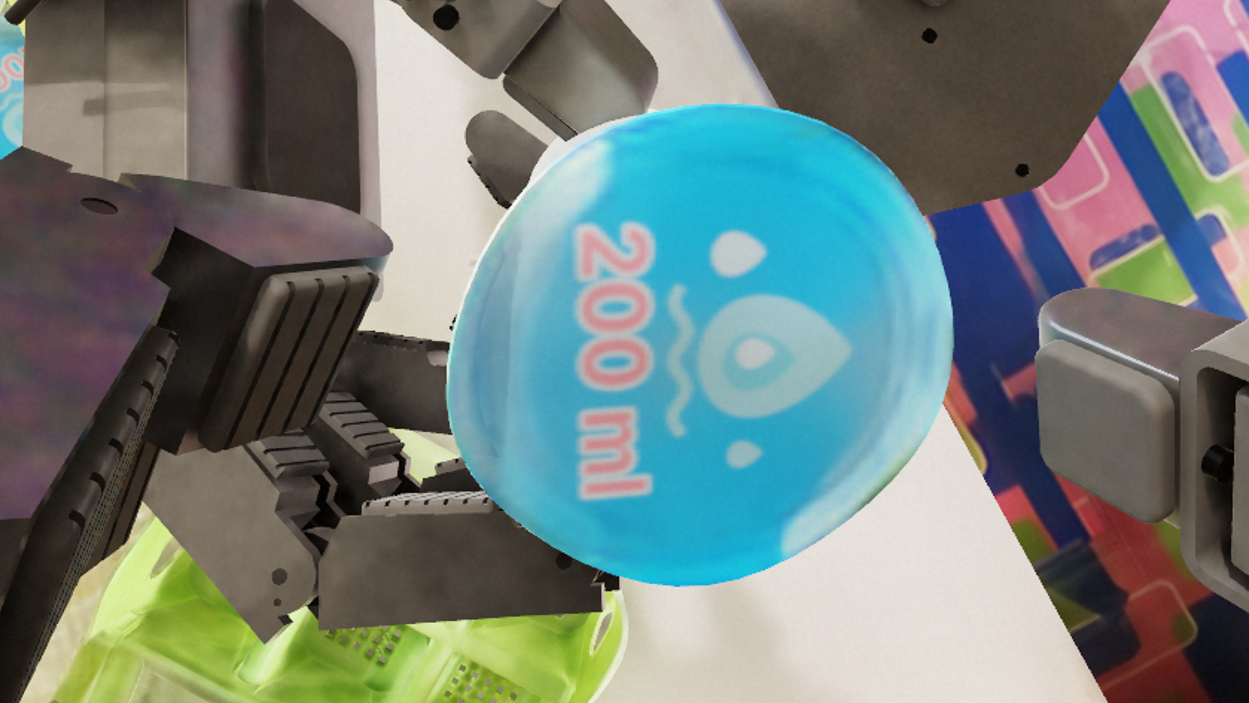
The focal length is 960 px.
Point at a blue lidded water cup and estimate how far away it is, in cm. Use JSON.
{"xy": [771, 283], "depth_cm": 13.1}
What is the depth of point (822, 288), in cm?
13.2
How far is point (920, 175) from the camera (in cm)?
85.2
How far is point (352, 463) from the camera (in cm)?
20.6
